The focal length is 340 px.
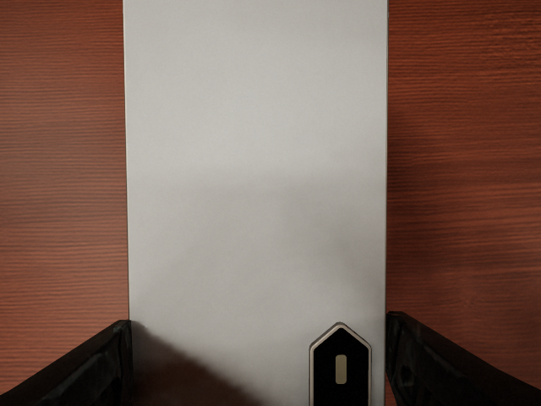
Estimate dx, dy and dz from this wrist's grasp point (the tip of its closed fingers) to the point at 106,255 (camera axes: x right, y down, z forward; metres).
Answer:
(-0.083, -0.012, 0.080)

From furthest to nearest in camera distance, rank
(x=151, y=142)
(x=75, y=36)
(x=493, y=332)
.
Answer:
(x=75, y=36) > (x=493, y=332) > (x=151, y=142)

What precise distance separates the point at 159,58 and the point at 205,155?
0.028 meters

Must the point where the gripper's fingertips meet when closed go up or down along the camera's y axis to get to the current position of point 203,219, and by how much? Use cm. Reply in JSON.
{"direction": "up", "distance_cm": 3.5}

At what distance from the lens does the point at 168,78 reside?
0.288 feet

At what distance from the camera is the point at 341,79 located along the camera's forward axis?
0.294 feet

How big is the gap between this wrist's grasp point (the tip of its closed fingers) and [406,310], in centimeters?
10.5

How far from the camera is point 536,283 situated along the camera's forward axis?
17.3 cm

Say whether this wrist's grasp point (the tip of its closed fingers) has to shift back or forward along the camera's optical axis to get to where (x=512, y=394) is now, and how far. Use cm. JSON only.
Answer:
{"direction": "back", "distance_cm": 4.1}

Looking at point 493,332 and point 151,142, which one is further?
point 493,332

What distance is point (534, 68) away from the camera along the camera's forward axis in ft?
0.629

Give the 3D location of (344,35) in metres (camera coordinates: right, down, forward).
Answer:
(0.020, -0.044, 0.089)

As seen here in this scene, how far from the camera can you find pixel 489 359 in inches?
6.60

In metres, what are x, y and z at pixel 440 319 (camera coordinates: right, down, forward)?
(0.087, 0.059, 0.171)

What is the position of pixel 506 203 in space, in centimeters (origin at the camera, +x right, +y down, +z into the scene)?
(12.6, 0.0, 18.0)

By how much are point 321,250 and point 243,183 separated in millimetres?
28

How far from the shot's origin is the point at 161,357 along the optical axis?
91 millimetres

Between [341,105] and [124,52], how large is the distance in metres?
0.058

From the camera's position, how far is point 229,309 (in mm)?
91

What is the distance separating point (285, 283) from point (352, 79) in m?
0.058

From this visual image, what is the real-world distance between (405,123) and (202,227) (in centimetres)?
14.4

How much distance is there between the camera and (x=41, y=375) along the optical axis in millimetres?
64

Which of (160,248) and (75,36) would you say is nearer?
(160,248)

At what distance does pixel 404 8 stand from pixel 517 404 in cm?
21.0

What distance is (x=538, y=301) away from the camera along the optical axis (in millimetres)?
172

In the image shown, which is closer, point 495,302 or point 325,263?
point 325,263

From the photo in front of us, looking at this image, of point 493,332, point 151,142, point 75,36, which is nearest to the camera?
point 151,142
